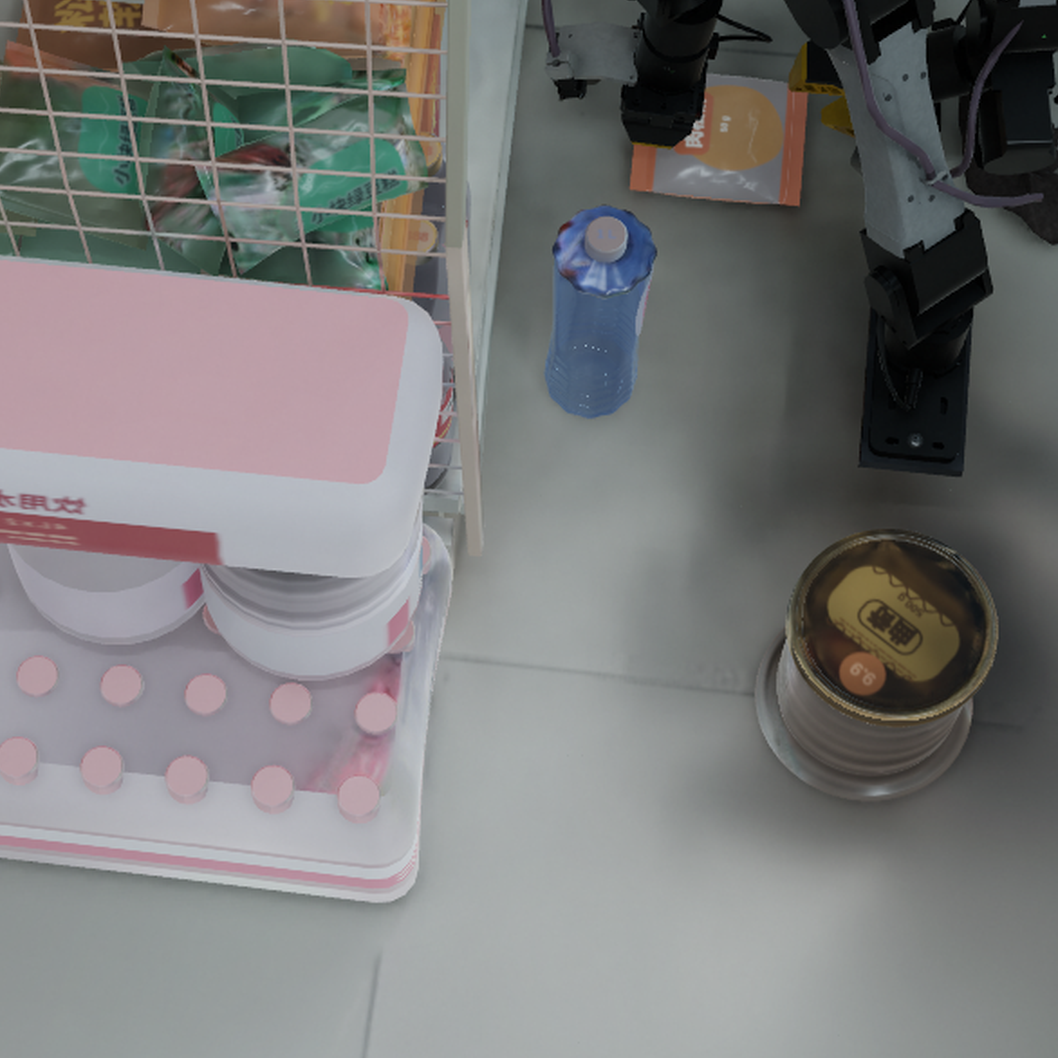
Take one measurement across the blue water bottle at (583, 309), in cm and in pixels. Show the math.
True size ≈ 7.2 cm
Endpoints: (552, 304), (642, 319)
Size in the image = √((642 − 552)² + (319 − 304)²) = 91 px
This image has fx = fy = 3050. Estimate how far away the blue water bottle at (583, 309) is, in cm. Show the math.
Depth = focal length × true size ÷ size in the image = 3050 × 7.2 ÷ 91 = 241.3 cm
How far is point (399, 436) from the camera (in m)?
1.949
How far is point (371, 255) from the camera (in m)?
2.088
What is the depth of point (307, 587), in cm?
206.8
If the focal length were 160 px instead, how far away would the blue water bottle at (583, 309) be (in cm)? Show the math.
Depth = focal length × true size ÷ size in the image = 160 × 7.2 ÷ 91 = 12.7 cm
